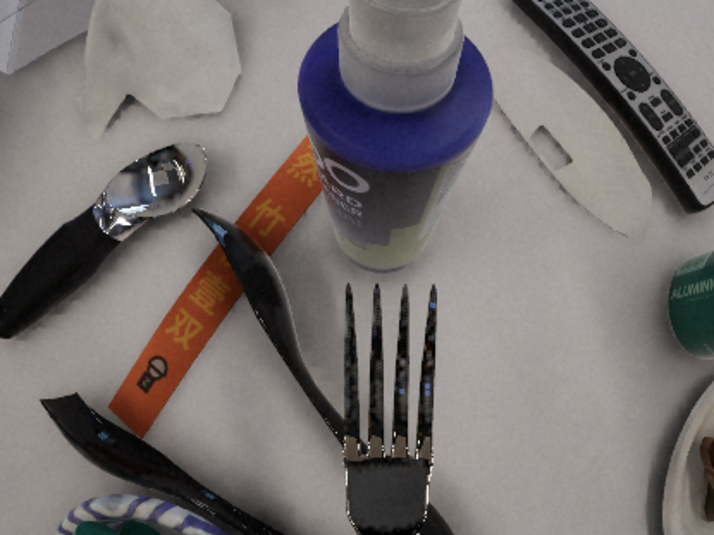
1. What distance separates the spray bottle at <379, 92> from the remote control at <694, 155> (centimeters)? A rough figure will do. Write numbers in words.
Twenty-five centimetres
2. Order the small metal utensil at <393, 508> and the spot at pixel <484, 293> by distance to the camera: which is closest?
The small metal utensil at <393, 508>
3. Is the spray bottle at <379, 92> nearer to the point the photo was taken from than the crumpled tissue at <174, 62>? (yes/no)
Yes
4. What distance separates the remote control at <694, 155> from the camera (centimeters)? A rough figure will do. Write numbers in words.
Twenty-two centimetres
